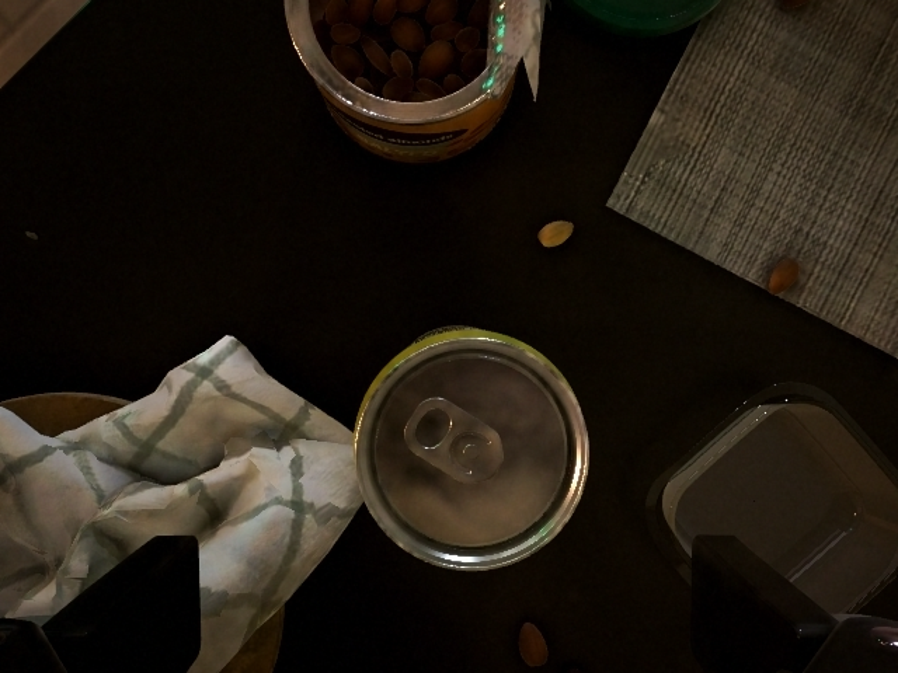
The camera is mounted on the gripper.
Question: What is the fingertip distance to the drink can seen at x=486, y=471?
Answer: Approx. 0.032 m

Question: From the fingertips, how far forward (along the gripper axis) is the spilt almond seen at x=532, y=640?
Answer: Approx. 0.163 m

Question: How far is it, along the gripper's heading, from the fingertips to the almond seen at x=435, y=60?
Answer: Approx. 0.134 m

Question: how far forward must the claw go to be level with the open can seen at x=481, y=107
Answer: Approx. 0.124 m

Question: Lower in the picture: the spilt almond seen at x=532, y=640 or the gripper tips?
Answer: The spilt almond seen at x=532, y=640

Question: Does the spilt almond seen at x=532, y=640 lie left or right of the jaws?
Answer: Right

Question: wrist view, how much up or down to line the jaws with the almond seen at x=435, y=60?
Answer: Up 0.139 m

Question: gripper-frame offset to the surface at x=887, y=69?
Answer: Right 0.190 m, up 0.150 m, forward 0.176 m

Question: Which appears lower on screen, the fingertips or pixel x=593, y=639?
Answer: Pixel x=593, y=639

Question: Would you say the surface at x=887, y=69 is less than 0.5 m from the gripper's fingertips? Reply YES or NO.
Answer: YES

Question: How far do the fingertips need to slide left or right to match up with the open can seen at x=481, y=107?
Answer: Right 0.013 m

